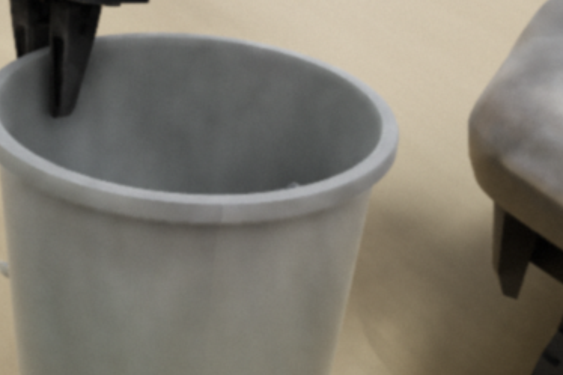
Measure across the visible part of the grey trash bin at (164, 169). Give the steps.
Physical size ≈ 18.4 cm
Edges: (7, 259), (356, 259)
Size in the image = 356 - 7 = 349 px
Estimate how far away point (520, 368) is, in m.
0.836
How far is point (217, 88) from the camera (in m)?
0.656
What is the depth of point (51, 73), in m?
0.586
